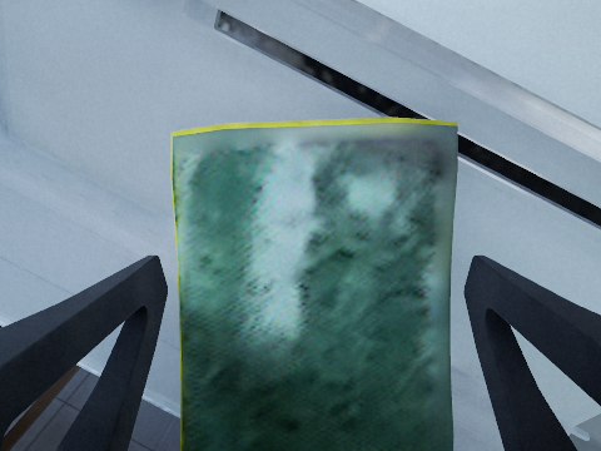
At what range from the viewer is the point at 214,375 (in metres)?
0.11

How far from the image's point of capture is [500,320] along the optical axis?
0.340 ft

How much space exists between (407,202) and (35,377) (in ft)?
0.30

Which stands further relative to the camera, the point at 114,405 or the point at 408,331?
the point at 408,331

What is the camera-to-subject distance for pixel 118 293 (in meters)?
0.09

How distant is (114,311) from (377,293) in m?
0.07

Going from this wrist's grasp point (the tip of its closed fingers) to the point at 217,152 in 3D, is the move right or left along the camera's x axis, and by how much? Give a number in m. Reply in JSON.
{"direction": "left", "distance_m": 0.026}

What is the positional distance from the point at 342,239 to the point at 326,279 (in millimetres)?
12

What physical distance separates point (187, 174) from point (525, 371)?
0.319 ft

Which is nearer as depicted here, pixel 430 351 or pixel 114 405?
pixel 114 405

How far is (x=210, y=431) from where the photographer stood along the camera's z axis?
11.1 centimetres

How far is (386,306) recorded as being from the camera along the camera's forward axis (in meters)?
0.12

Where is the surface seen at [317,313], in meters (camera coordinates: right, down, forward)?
(0.005, 0.025, 0.115)

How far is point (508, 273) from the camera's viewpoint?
96 mm

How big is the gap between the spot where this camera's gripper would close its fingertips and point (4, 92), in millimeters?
154

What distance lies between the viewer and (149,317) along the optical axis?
10.8 cm

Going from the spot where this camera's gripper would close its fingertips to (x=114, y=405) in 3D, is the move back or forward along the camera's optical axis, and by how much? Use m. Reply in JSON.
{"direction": "back", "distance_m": 0.022}

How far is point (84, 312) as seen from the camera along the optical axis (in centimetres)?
8.0

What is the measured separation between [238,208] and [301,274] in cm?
2.5

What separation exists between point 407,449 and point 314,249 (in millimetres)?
62

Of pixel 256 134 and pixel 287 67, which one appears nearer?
pixel 256 134

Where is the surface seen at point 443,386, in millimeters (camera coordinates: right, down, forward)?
(41, 46, 116)

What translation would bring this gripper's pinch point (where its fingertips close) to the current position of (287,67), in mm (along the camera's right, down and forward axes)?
(-8, -64, 13)

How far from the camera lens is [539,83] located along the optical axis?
0.05 meters

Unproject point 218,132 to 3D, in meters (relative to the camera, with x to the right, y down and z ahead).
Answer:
(-0.022, -0.024, 0.106)
